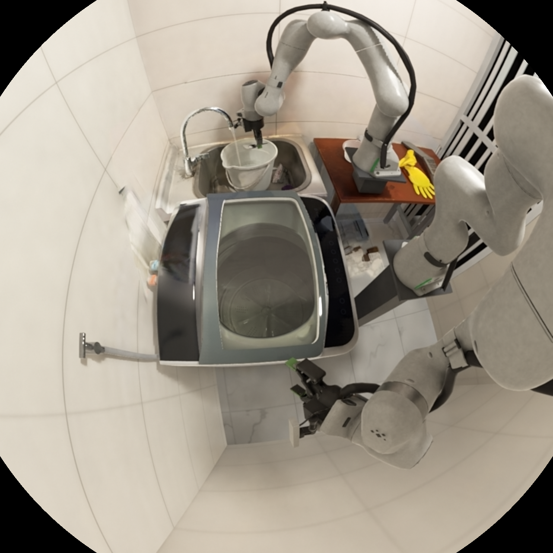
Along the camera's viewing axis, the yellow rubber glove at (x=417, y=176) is 98.2cm out.
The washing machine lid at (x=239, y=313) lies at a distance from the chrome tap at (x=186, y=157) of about 73.4cm.
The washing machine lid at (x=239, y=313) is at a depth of 63.9cm.
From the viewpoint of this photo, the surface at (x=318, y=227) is 78.8cm away.
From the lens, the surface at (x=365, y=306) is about 98.9cm away.
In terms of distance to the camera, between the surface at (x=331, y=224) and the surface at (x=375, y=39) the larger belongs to the surface at (x=331, y=224).
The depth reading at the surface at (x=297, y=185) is 111.5cm.
